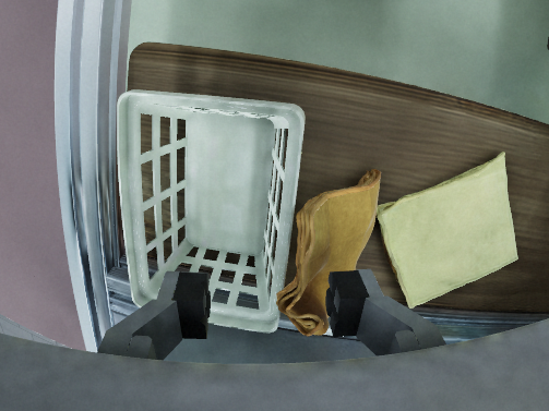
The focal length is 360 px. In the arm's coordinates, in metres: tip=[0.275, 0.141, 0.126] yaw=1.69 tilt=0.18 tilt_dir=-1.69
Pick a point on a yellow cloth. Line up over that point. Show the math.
Yellow cloth: pixel (479, 236)
Going straight down, the gripper lands at: (286, 198)
Offset right in the image ≈ 0.148 m
Offset up in the image ≈ -0.044 m
Image right, in the arm's axes = (cos(yaw), sin(yaw)) = (cos(1.69), sin(1.69)) = (-0.119, 0.993)
Image up, in the arm's axes = (-sin(yaw), cos(yaw)) = (-0.993, -0.119)
Move = offset right × image right + offset up × image up = 0.148 × (-0.119, 0.993) + (-0.044) × (-0.993, -0.119) = (0.026, 0.152) m
Target = tip + move = (0.275, 0.141) + (0.026, 0.152) = (0.301, 0.293) m
Distance to move = √(0.026² + 0.152²) = 0.154 m
Already lined up (within 0.02 m)? 0.154 ≥ 0.02, so no
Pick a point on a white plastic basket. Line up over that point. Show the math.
White plastic basket: pixel (225, 224)
Going straight down, the gripper lands at: (286, 198)
Offset right in the image ≈ -0.049 m
Offset up in the image ≈ -0.048 m
Image right, in the arm's axes = (cos(yaw), sin(yaw)) = (cos(1.69), sin(1.69)) = (-0.119, 0.993)
Image up, in the arm's axes = (-sin(yaw), cos(yaw)) = (-0.993, -0.119)
Move = offset right × image right + offset up × image up = -0.049 × (-0.119, 0.993) + (-0.048) × (-0.993, -0.119) = (0.053, -0.043) m
Target = tip + move = (0.275, 0.141) + (0.053, -0.043) = (0.328, 0.098) m
Distance to move = √(0.053² + (-0.043)²) = 0.068 m
Already lined up (within 0.02 m)? 0.068 ≥ 0.02, so no
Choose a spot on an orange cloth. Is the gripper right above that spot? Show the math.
Orange cloth: pixel (347, 221)
Going straight down, the gripper lands at: (286, 198)
Offset right in the image ≈ 0.036 m
Offset up in the image ≈ -0.014 m
Image right, in the arm's axes = (cos(yaw), sin(yaw)) = (cos(1.69), sin(1.69)) = (-0.119, 0.993)
Image up, in the arm's axes = (-sin(yaw), cos(yaw)) = (-0.993, -0.119)
Move = offset right × image right + offset up × image up = 0.036 × (-0.119, 0.993) + (-0.014) × (-0.993, -0.119) = (0.010, 0.037) m
Target = tip + move = (0.275, 0.141) + (0.010, 0.037) = (0.285, 0.178) m
Distance to move = √(0.010² + 0.037²) = 0.038 m
Lined up (within 0.02 m)? 0.038 ≥ 0.02, so no
